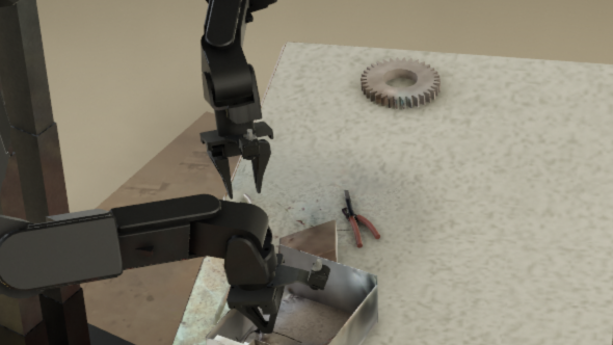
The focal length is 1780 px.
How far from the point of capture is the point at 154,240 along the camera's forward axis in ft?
7.79

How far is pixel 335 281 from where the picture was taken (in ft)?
8.44

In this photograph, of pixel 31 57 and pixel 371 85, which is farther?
pixel 371 85

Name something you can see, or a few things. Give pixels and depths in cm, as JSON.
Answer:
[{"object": "toothed metal ring", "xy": [432, 84], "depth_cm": 304.4}]

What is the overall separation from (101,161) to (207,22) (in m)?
1.65

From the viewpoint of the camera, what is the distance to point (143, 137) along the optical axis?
4378 mm

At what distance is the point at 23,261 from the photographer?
2286 mm

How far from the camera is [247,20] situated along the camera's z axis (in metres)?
2.76

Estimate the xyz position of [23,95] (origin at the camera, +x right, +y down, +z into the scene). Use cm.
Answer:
(-42.6, -11.6, 267.2)

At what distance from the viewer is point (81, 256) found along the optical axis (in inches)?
90.98

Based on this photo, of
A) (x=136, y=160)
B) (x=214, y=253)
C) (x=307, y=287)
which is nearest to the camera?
(x=214, y=253)

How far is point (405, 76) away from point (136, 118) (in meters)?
1.48

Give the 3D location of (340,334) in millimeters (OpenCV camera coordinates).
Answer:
(47, 224, 2460)

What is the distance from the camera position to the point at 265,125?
2.70 metres

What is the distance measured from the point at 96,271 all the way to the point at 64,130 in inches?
84.12

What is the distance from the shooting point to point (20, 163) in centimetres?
276.3

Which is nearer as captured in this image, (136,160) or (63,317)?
(63,317)

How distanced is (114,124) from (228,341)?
2.05m
